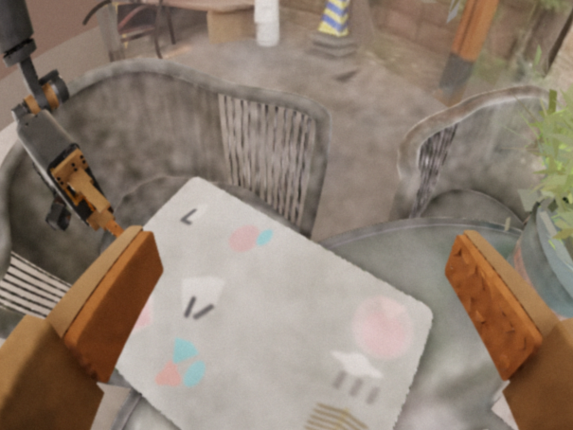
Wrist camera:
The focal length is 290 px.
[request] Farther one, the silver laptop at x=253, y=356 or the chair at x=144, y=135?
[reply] The chair.
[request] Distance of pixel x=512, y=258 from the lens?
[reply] About 23.9 centimetres.
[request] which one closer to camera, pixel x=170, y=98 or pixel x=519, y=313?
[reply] Pixel x=519, y=313.
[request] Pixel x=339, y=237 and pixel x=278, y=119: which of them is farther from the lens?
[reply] Pixel x=278, y=119.
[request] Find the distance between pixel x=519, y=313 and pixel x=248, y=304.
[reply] About 22.5 centimetres.
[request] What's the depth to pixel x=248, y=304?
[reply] About 24.1 centimetres.
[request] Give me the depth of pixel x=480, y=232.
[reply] About 30.6 centimetres.
